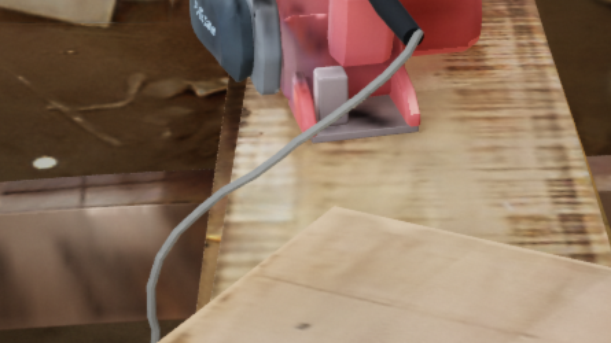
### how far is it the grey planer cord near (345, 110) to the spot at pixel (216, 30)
Roughly 7.4 inches

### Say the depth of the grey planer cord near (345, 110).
Roughly 35.9 inches

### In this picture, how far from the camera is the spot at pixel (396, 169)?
Roughly 38.3 inches

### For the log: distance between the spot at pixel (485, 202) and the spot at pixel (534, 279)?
Roughly 4.9 inches

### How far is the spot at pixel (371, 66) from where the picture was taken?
Roughly 40.9 inches

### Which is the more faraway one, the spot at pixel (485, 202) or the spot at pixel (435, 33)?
The spot at pixel (435, 33)

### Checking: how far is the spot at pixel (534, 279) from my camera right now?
Roughly 32.0 inches

